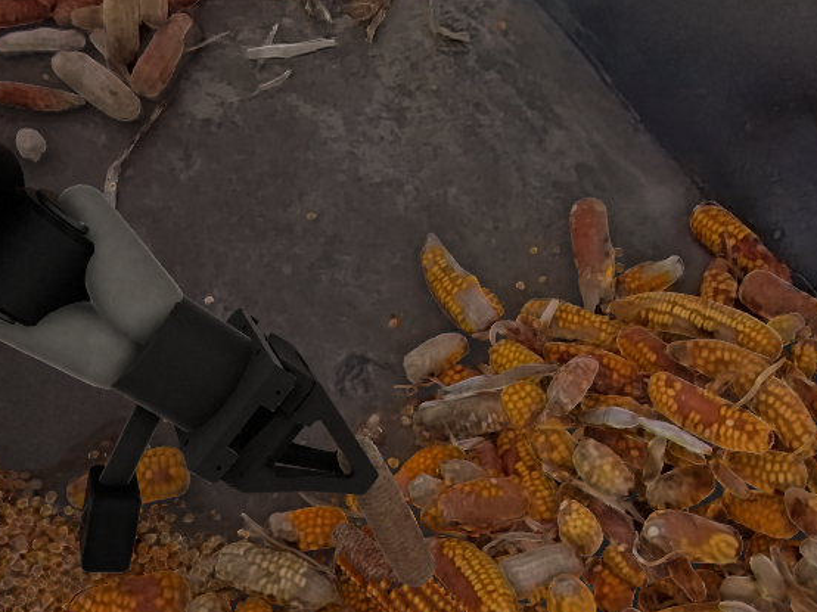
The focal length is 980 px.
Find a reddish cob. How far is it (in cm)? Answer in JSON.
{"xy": [39, 101], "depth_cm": 84.9}
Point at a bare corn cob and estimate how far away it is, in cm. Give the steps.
Location: (412, 565)
Edge pixels: (367, 521), (405, 501)
Size in the image = sqrt((405 - 367)^2 + (521 - 501)^2) = 43 px
Actual size ≈ 2.4 cm
Distance from the camera = focal length * actual size / size in the image = 980 * 2.4 / 43 = 54.7 cm
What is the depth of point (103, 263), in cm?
46.2
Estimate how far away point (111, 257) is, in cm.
46.3
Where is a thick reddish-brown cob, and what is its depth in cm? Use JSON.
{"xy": [161, 71], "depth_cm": 86.9}
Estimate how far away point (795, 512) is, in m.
0.71
